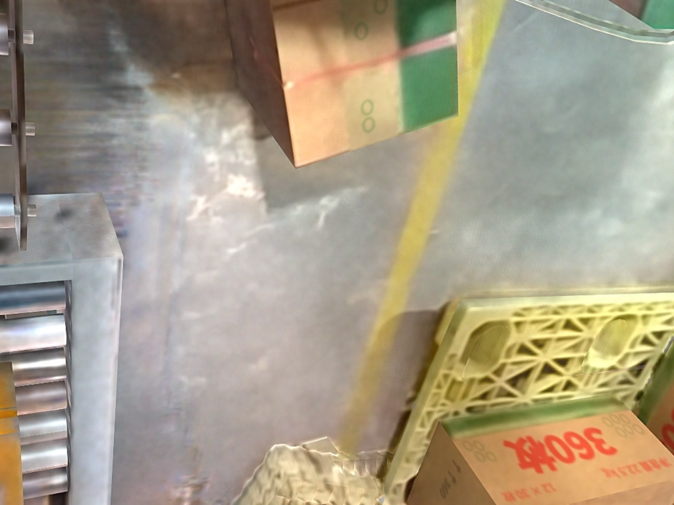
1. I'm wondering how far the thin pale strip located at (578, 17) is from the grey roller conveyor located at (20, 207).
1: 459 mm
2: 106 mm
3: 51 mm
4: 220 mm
1
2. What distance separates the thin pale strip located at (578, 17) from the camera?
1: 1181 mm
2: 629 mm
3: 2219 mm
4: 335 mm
2
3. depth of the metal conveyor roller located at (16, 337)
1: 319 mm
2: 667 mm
2
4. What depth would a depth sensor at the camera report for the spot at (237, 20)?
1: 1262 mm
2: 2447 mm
1
